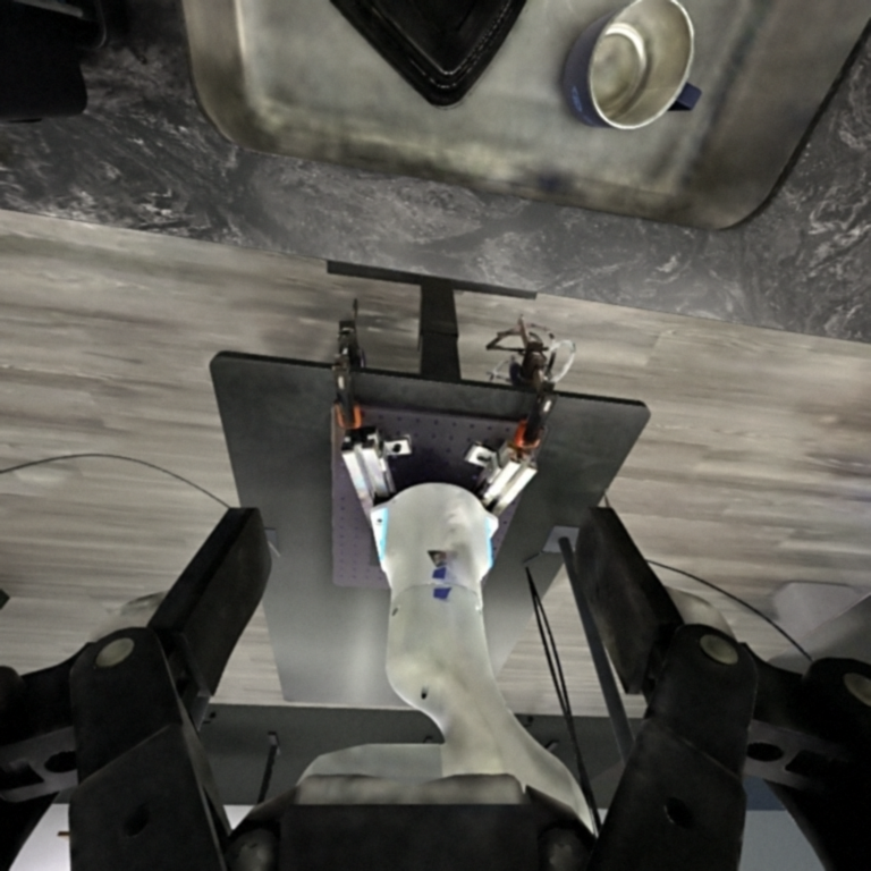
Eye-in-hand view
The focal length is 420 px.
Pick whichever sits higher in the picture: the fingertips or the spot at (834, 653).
In the picture, the fingertips appear higher than the spot at (834, 653).
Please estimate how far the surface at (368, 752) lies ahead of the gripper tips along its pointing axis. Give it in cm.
The surface at (368, 752): 8.9cm.
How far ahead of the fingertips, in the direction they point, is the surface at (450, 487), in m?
About 0.367m, forward only.
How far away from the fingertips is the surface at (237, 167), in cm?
Roughly 39.8cm.
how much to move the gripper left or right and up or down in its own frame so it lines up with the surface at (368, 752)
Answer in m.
To center the surface at (368, 752) on the tool axis, the gripper moves 0.055m to the left and 0.327m down.
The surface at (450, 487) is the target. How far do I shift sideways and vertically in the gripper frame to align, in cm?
Move 2.4cm to the right and 24.5cm down.
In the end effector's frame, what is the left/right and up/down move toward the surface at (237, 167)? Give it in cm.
It's 17.4cm to the left and 11.9cm up in the gripper's frame.
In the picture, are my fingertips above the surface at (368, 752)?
Yes.
